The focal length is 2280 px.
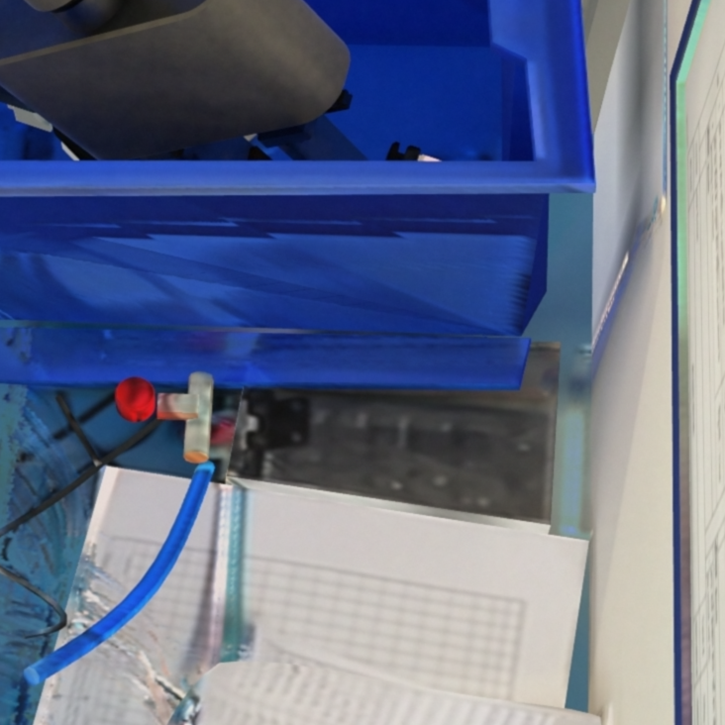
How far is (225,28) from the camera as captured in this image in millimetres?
927

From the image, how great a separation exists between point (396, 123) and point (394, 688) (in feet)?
0.980

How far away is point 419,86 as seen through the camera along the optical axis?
3.788 feet

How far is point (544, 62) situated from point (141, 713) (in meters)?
0.334

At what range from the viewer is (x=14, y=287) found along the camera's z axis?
3.482 ft

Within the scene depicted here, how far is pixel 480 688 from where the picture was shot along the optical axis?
1.017 m

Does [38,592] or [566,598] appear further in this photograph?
[566,598]

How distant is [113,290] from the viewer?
1.059 metres

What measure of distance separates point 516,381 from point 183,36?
0.808 feet

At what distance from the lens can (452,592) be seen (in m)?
1.041

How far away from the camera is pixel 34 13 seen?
0.991m

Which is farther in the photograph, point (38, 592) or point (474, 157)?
point (474, 157)

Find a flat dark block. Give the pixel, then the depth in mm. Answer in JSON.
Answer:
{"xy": [513, 434], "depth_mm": 1076}

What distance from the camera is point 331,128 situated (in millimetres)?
1038

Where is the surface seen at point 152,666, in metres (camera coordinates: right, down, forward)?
(-0.094, 0.135, 1.012)

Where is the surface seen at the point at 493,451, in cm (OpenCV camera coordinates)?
(6.2, 4.2, 107.1)

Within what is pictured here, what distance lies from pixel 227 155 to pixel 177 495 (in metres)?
0.159

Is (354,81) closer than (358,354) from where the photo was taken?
No
